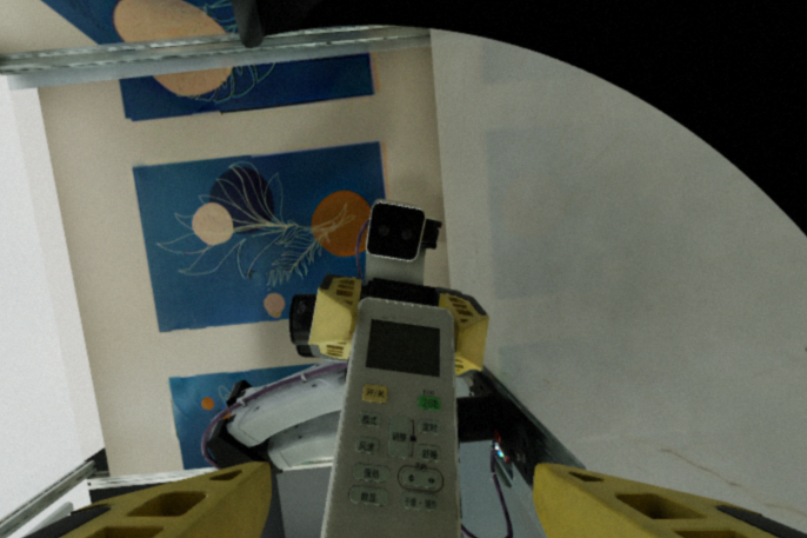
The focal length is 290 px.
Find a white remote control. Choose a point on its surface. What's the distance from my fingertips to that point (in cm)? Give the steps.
Where the fingertips would meet: at (399, 477), depth ≈ 8.7 cm
White remote control: at (386, 527), depth ≈ 11.1 cm
Forward = object depth − fingertip depth = 11.1 − 8.7 = 2.4 cm
Right of the fingertips ≈ -0.3 cm
Down from the fingertips ≈ 3.5 cm
Distance = √(forward² + right² + down²) = √(2.4² + (-0.3)² + 3.5²) = 4.3 cm
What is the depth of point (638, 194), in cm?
17.8
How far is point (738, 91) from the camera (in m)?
0.012
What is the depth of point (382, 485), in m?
0.118
